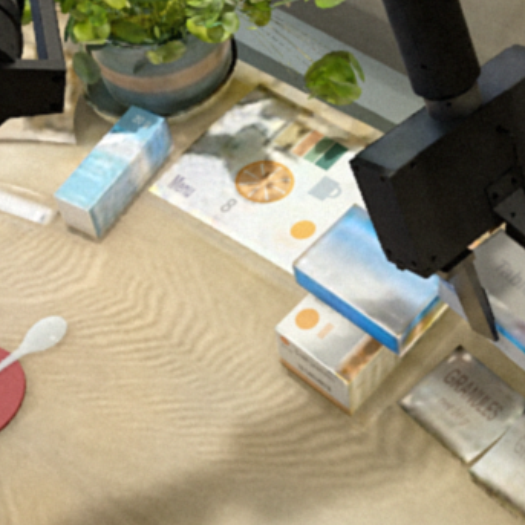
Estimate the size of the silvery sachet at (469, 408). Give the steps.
True span ≈ 7.3 cm
Edges: (431, 370), (498, 437)
Span in the image = √((498 − 431)² + (437 − 370)²) = 95 px
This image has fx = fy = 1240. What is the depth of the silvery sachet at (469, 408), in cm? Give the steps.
Depth = focal length × true span / span in the image = 1240 × 7.3 / 95 = 95.3 cm
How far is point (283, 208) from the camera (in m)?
1.07
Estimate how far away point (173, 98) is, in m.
1.13
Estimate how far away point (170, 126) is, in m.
1.14
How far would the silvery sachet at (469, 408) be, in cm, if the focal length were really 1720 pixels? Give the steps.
Depth = focal length × true span / span in the image = 1720 × 7.3 / 95 = 132.2 cm
